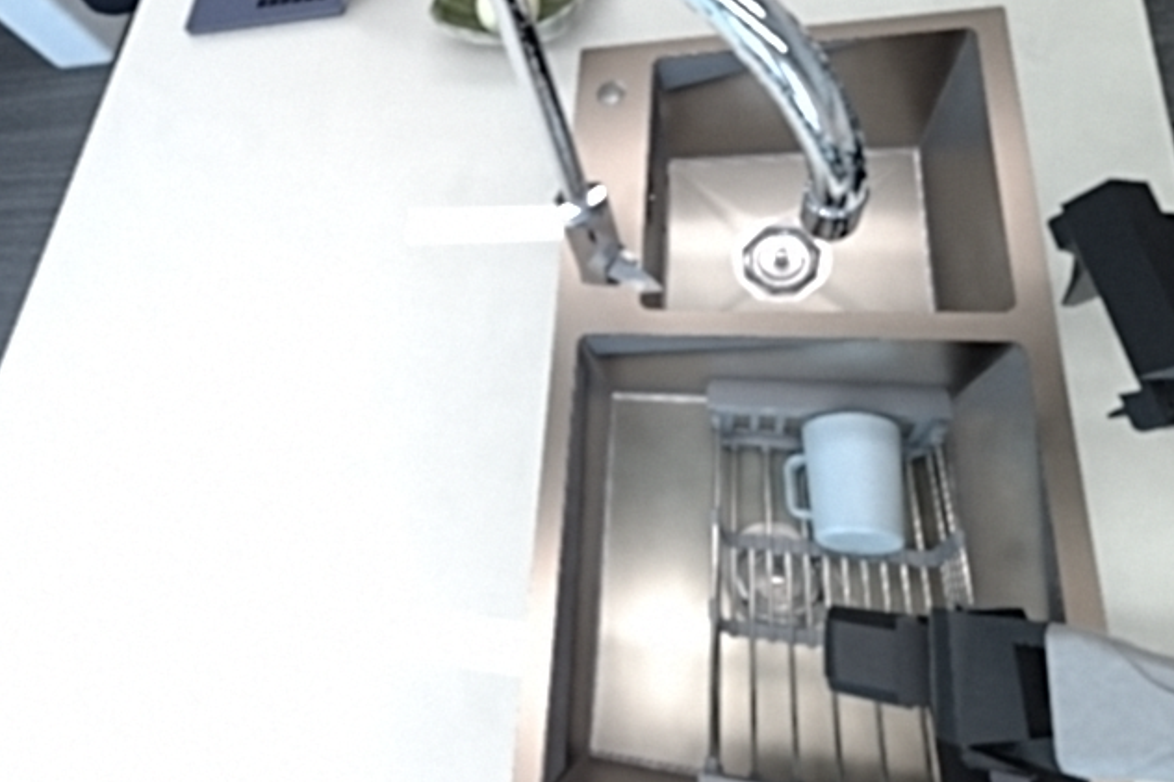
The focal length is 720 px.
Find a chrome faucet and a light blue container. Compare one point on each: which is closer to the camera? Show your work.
Chrome faucet: pixel (796, 71), depth ≈ 24.5 cm
Light blue container: pixel (841, 482), depth ≈ 67.1 cm
Compare the depths: 24.5 < 67.1
Closer: chrome faucet
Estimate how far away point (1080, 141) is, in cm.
62.5
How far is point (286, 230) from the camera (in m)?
0.84
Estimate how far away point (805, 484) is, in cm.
76.9
